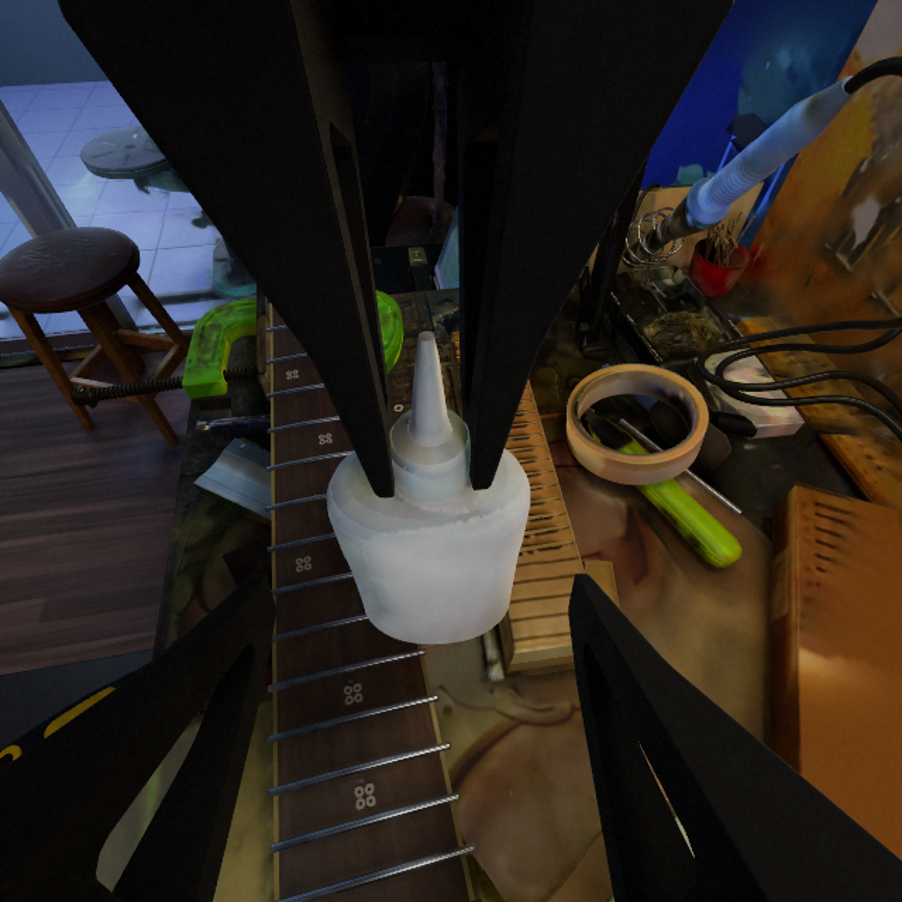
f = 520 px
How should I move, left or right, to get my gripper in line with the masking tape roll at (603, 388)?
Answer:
The masking tape roll at (603, 388)? right.
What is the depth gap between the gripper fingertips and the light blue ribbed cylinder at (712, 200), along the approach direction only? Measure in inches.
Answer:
The light blue ribbed cylinder at (712, 200): 12.1 in.
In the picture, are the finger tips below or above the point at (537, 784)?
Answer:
In the picture, the finger tips are above the point at (537, 784).
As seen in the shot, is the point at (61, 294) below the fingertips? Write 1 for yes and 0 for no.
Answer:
0.
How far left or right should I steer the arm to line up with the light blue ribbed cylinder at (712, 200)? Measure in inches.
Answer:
7.3 in to the right to line up with the light blue ribbed cylinder at (712, 200).
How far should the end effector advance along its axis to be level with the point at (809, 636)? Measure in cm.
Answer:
8.6 cm along the approach axis.
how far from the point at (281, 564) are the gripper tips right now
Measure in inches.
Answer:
Around 4.2 in, I'd say.
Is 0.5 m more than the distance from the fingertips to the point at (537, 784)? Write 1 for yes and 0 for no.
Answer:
1
